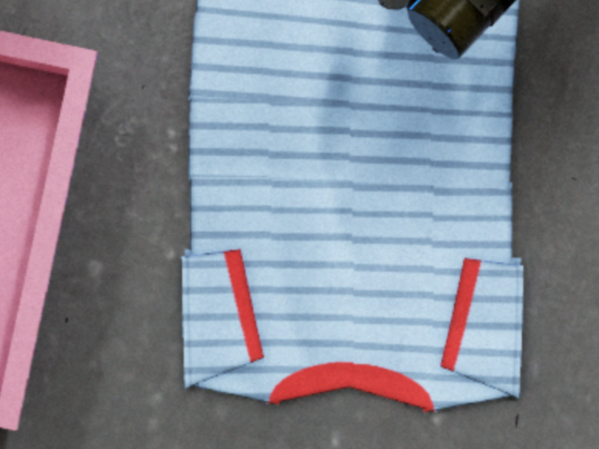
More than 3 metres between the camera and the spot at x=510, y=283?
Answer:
no
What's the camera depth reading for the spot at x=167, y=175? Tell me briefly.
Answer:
Roughly 1.92 metres from the viewpoint.
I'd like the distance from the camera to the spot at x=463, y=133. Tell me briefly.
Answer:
Close to 1.92 metres.
